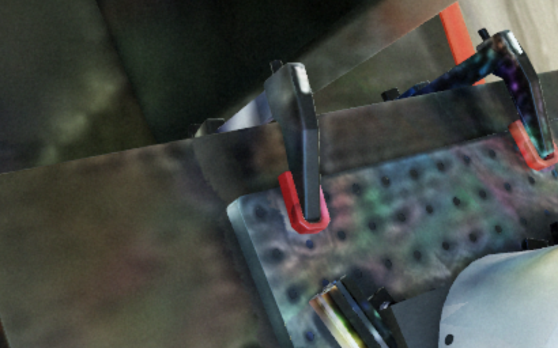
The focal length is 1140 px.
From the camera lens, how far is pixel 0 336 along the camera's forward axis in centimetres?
57.0

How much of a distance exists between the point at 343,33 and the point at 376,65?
660mm

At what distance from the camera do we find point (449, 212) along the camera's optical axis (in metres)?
0.74

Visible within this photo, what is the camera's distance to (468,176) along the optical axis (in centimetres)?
76.7

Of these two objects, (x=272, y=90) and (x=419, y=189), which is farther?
(x=419, y=189)

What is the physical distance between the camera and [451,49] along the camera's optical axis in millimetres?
2184

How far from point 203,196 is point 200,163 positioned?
21 mm

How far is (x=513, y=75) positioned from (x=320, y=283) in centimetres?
23.1

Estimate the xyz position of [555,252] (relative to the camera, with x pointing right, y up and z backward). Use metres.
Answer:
(0.153, -0.043, -0.641)

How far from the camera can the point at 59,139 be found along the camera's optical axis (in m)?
1.65

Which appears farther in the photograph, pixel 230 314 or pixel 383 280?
pixel 383 280

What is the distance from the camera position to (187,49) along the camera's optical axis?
1.61m

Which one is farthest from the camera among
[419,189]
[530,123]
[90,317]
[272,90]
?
[530,123]

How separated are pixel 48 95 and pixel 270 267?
3.564ft

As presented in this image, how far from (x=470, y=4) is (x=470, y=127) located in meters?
1.50

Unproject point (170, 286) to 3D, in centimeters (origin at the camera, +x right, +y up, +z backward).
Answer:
(-6.0, -6.2, -62.7)

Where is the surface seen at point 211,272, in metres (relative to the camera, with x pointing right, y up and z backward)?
(-0.038, -0.056, -0.645)

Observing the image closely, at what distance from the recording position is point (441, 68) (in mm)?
2150

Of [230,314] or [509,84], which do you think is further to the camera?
[509,84]

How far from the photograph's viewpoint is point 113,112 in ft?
5.65

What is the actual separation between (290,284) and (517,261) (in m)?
0.13

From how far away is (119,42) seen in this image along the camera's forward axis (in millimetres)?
1755

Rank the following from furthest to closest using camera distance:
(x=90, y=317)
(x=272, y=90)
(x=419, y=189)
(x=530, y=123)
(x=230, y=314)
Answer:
(x=530, y=123) → (x=419, y=189) → (x=272, y=90) → (x=230, y=314) → (x=90, y=317)
